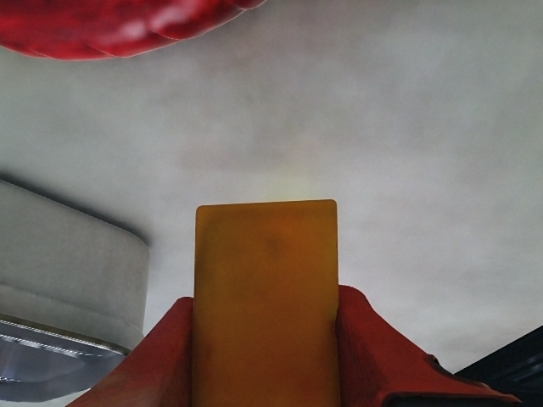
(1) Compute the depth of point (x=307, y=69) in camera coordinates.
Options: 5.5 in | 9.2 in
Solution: 5.5 in
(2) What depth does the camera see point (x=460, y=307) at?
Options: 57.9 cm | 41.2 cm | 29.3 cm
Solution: 29.3 cm
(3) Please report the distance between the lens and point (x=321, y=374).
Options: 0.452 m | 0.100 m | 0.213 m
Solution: 0.100 m
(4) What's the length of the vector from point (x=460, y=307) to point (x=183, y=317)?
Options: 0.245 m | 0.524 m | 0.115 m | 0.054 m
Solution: 0.245 m
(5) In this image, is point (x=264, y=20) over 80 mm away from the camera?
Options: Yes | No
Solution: Yes
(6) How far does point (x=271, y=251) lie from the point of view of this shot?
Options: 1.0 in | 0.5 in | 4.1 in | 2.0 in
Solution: 4.1 in
